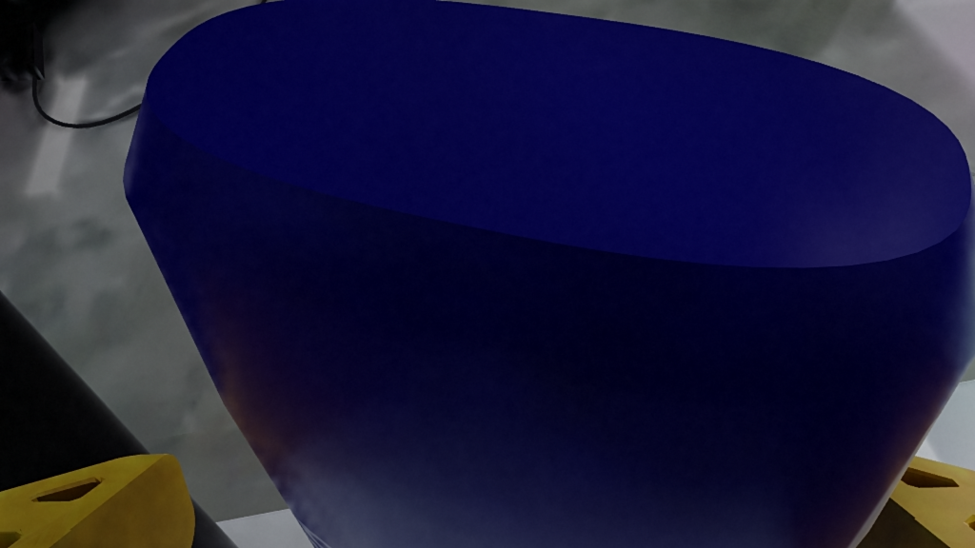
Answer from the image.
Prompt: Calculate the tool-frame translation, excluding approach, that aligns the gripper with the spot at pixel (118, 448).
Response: It's 5.8 cm left and 1.2 cm down in the gripper's frame.

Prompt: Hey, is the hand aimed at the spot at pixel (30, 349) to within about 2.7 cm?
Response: no

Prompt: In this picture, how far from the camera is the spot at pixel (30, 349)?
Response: It's roughly 9.8 cm from the lens.

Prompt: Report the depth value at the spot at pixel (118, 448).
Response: Looks like 11.7 cm.

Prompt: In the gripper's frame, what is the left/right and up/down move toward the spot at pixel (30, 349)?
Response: Move 6.0 cm left and 1.3 cm up.

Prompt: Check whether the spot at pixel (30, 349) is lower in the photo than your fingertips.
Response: No.

